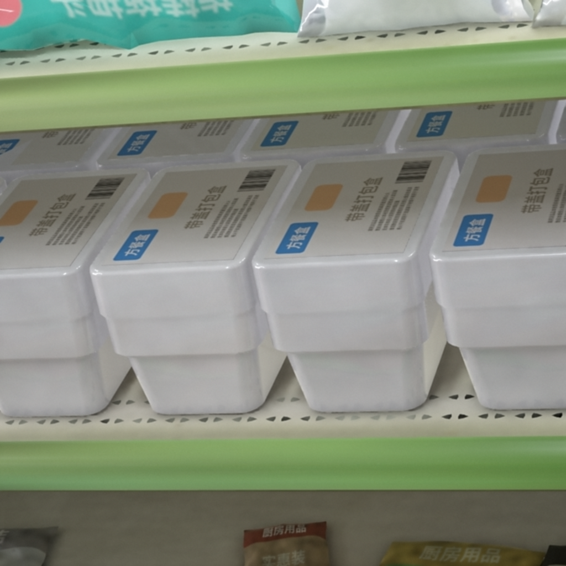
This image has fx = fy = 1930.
- depth at the surface at <564, 411>: 4.2 ft.
- the surface at <424, 82> depth: 3.8 ft.
- depth of the surface at <331, 227>: 4.3 ft.
- the surface at <403, 221> compared to the surface at <264, 498>, nearer: The surface at <403, 221>.
- the surface at <424, 82> distance from the surface at <331, 227>: 0.6 ft.
- viewer distance to the surface at <413, 189>: 4.4 ft.
